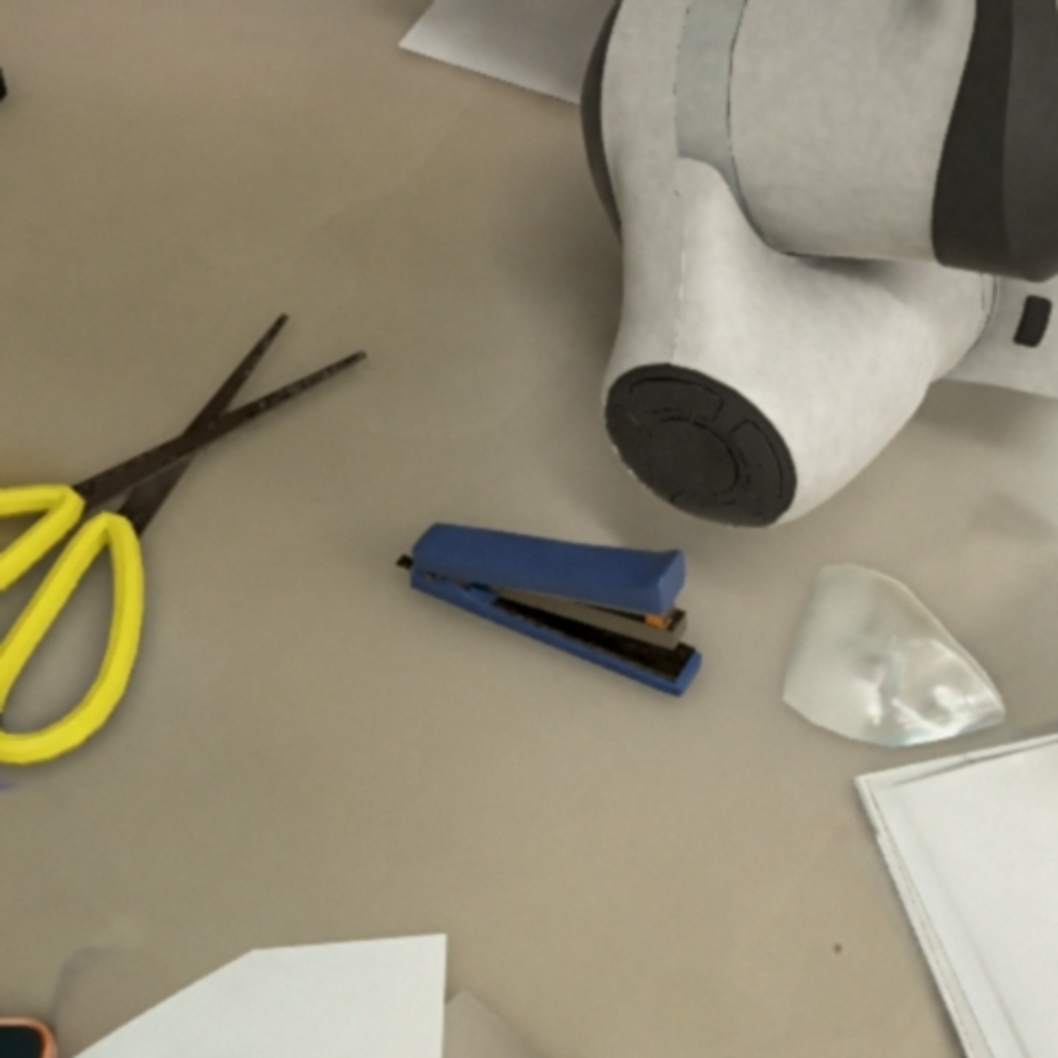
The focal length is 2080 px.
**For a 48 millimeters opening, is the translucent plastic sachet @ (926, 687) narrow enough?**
No

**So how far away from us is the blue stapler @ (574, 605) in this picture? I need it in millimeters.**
Close to 778 millimeters.

